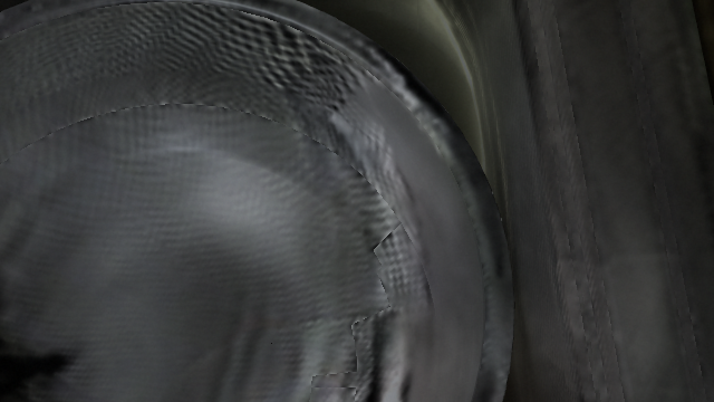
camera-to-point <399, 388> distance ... 60.7 cm
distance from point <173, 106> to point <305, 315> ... 7.1 cm
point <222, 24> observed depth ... 60.8 cm
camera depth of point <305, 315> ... 62.8 cm
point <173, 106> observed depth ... 63.4 cm
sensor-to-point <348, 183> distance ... 62.4 cm
